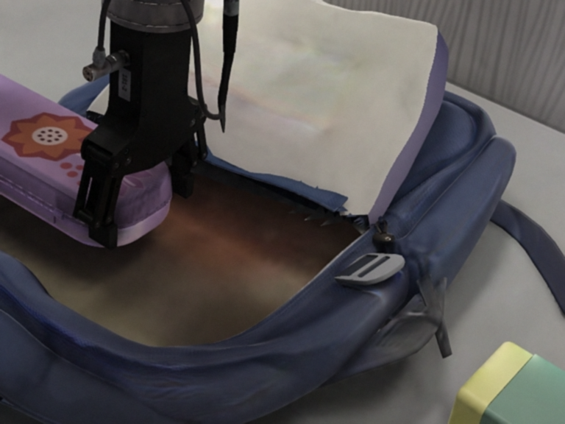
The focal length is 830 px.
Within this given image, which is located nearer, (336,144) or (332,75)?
(336,144)

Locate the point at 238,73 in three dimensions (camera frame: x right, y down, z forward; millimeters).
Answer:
(-34, -107, 639)

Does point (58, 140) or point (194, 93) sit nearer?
point (58, 140)

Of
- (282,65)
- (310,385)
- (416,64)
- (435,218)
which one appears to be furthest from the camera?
(282,65)

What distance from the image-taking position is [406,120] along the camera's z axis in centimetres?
57.6

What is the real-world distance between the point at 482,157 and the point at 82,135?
28.9 centimetres

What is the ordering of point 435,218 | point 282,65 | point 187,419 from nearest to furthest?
point 187,419
point 435,218
point 282,65

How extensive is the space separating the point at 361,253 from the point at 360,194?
0.160ft

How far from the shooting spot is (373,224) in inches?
21.22

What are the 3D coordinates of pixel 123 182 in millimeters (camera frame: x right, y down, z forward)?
(-105, -19, 547)

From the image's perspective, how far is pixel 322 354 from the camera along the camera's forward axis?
1.477 ft

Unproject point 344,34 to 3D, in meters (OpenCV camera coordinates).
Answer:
(0.048, -0.138, 0.642)

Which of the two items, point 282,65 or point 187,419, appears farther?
point 282,65

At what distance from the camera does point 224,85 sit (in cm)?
46.3

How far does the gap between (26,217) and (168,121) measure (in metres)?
0.18

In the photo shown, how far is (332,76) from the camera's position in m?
0.62

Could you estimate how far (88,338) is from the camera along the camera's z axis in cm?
42.6

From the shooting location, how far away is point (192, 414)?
430 mm

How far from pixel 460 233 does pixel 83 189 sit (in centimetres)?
24.2

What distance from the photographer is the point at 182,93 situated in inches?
19.98

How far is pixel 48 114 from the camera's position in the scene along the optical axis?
0.60 m

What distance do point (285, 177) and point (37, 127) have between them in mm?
180

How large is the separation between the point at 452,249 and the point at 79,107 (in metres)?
0.34
